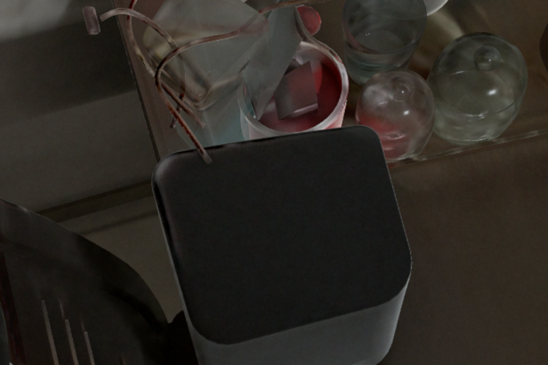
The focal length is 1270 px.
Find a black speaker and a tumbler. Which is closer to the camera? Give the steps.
Black speaker: at (306, 280), depth ~ 92.8 cm
Tumbler: at (380, 26), depth ~ 121.0 cm
Depths: 92.8 < 121.0
Closer to the camera: black speaker
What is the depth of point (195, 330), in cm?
92.0
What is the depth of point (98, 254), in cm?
114.2
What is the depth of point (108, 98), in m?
1.612
